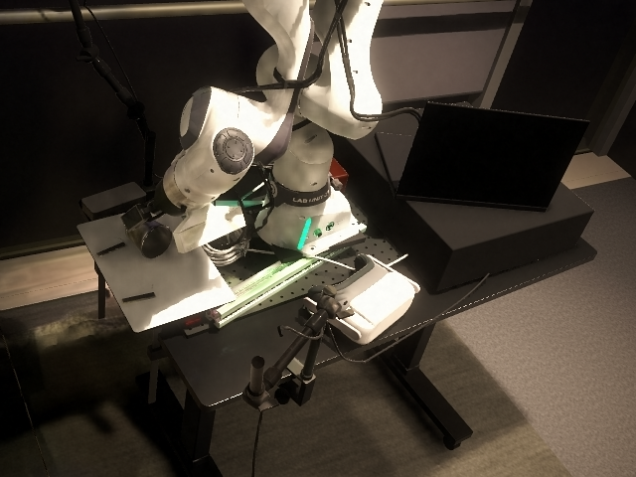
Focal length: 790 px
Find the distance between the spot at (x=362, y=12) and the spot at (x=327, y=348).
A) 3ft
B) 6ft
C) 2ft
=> C
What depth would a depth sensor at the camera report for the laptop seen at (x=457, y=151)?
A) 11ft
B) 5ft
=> B
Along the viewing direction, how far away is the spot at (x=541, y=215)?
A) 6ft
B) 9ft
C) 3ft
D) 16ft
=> A
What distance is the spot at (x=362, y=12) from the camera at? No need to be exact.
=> 4ft
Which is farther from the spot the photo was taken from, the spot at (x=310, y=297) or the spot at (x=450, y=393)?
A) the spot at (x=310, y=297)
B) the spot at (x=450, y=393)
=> B
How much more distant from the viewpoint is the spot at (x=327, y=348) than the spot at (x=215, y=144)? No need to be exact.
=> 1ft
